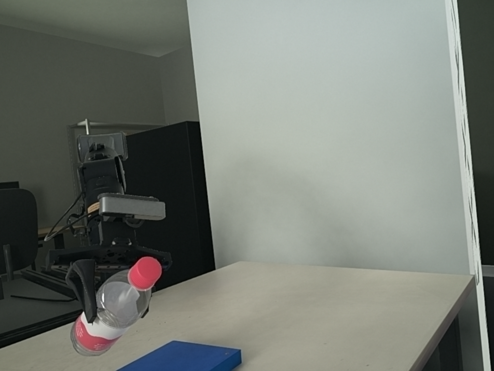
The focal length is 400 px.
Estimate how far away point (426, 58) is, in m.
0.974
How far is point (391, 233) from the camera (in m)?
1.062
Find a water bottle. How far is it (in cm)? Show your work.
Position in the image: (120, 309)
Endpoints: (99, 288), (134, 323)
Apparent size = sqrt((134 - 99)^2 + (323 - 288)^2) = 49 px
True size: about 6.0 cm
Distance = focal length * true size / apparent size = 400 * 6.0 / 49 = 49.0 cm
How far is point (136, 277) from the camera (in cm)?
44.2
